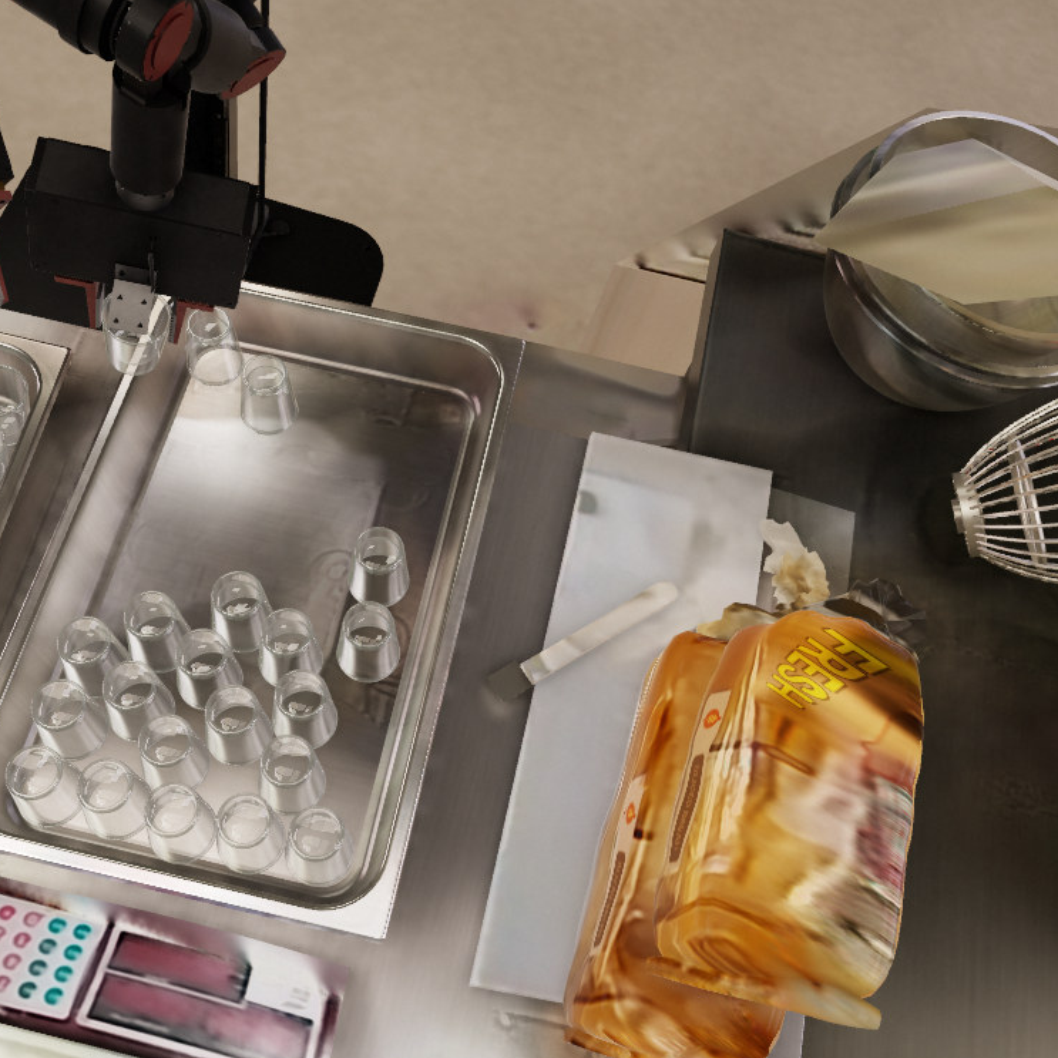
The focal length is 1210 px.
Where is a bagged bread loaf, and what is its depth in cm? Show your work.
Pixel: (776, 875)
Opposite edges: (684, 764), (914, 813)
Size in the image = √((914 - 684)² + (813 - 764)²) = 235 px
Actual size ≈ 15.2 cm
Distance = focal length × actual size / size in the image = 1210 × 15.2 / 235 = 78.3 cm
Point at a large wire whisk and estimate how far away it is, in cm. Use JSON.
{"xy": [970, 517], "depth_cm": 108.9}
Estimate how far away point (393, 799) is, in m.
0.903
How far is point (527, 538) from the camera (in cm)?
109.6
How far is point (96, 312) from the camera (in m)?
0.894
